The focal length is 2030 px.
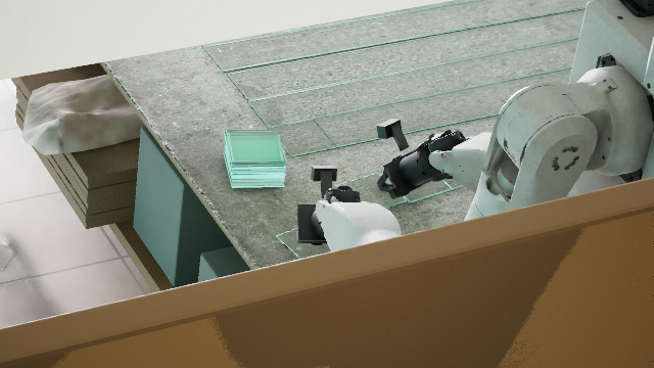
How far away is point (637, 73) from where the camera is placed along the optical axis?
9.327 ft

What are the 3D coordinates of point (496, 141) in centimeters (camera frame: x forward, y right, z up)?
(287.2, 23.9, 6.0)

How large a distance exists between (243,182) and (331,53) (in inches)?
20.60

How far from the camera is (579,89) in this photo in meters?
2.844

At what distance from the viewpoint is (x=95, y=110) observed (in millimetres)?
4484

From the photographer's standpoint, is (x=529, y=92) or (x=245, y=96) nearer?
(x=529, y=92)

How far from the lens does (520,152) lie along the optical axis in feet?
9.206

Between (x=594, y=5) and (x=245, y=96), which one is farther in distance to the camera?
(x=245, y=96)

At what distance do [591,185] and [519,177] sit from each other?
219mm

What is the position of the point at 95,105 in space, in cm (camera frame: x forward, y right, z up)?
(450.4, -51.3, 17.3)

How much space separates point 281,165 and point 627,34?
3.487 ft

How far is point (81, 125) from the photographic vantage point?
4389mm

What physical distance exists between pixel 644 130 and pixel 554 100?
13.5cm

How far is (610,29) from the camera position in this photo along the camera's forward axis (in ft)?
9.462

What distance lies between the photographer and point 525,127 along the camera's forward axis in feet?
9.189

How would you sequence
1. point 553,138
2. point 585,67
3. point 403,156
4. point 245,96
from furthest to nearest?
point 245,96 → point 403,156 → point 585,67 → point 553,138

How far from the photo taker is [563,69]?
426.1 centimetres
